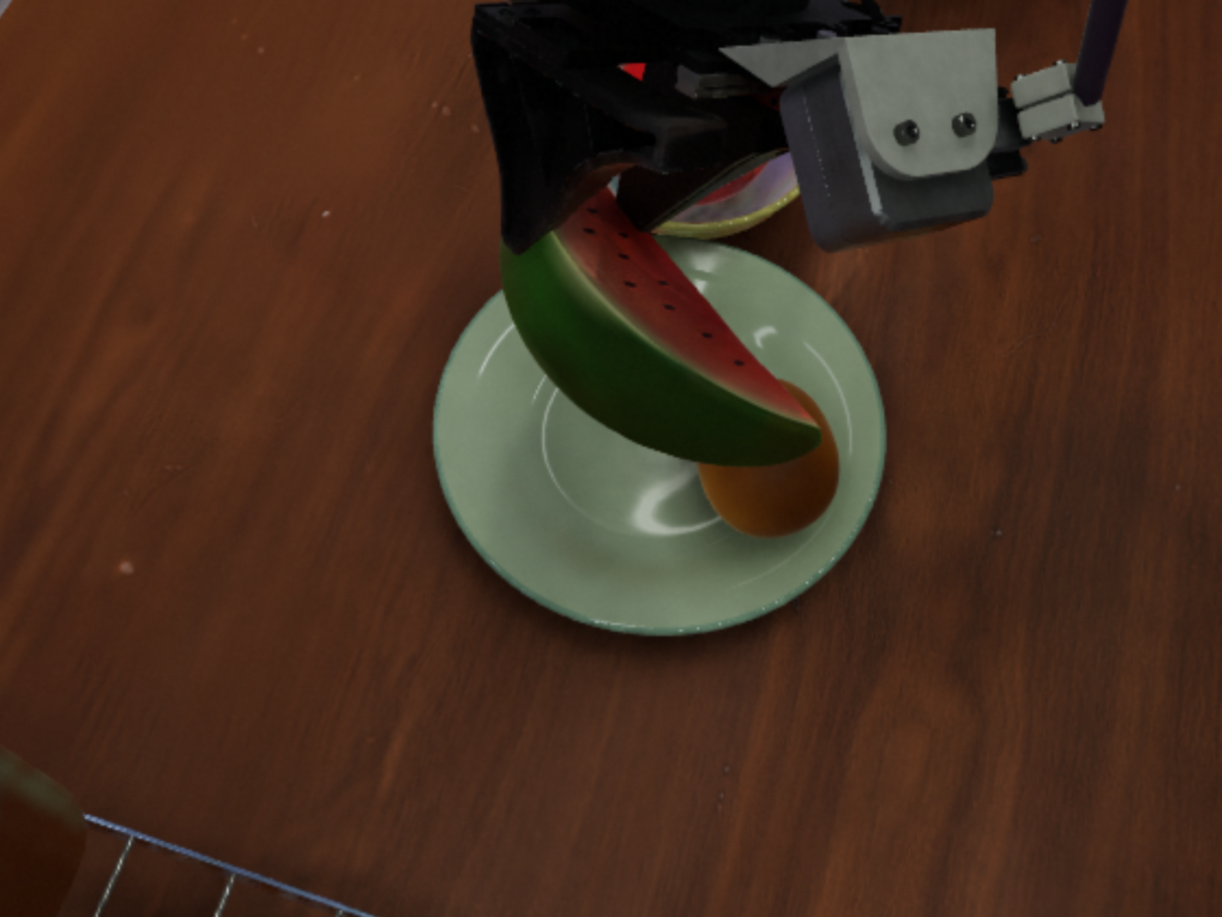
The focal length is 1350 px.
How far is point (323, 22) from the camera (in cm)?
71.1
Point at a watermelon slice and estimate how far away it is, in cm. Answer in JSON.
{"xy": [634, 321], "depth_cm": 41.7}
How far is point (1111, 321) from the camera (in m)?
0.601
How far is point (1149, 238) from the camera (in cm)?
62.3
